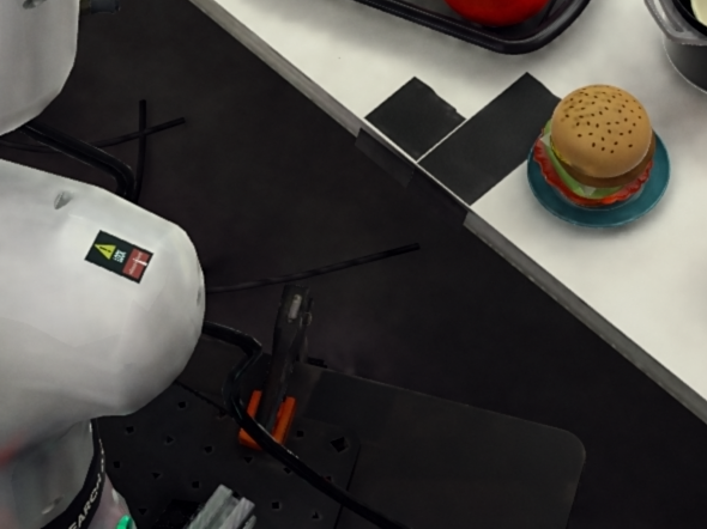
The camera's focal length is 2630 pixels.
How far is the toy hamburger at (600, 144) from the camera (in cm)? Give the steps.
True size ≈ 7.8 cm
Edges: (561, 192), (637, 100)
Size in the image = √((637 − 561)² + (192 − 100)²) = 119 px
Depth = focal length × true size / size in the image = 2630 × 7.8 / 119 = 172.4 cm
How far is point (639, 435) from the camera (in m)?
2.505
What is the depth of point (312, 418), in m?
1.651
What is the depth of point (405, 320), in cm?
257.2
